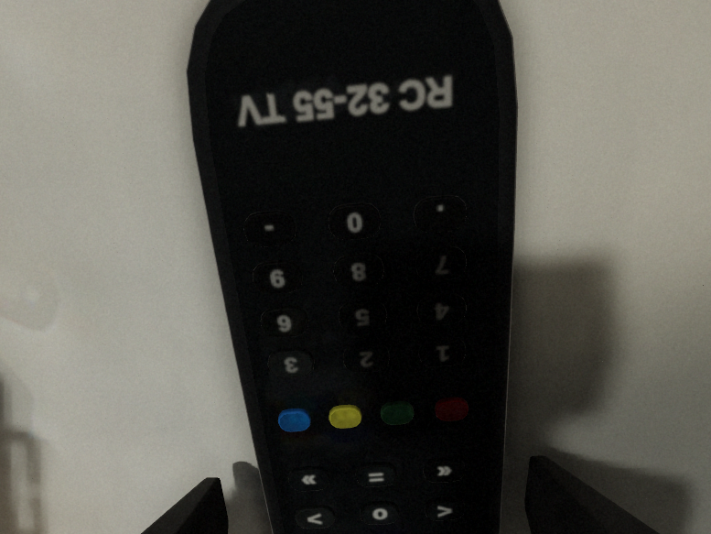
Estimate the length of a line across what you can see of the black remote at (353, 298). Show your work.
Real size ≈ 4.8 cm
Endpoints: (223, 298), (512, 298)
Size in the image = 512 − 223 = 289 px
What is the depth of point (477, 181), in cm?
7.5
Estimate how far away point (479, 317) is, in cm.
8.4
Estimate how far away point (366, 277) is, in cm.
8.0
